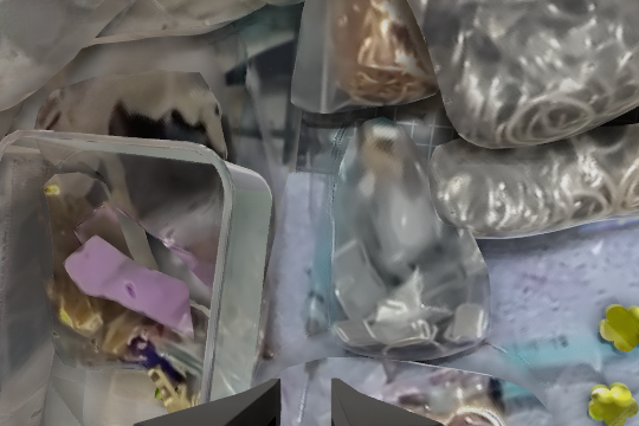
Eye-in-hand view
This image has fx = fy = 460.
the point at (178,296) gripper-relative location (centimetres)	left: 6.8, up: 1.1, forward: 7.4
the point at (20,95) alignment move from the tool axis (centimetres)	left: 15.1, up: 11.3
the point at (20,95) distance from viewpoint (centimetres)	23.6
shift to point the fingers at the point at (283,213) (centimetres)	left: 1.7, up: 5.1
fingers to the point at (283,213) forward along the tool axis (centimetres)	9.4
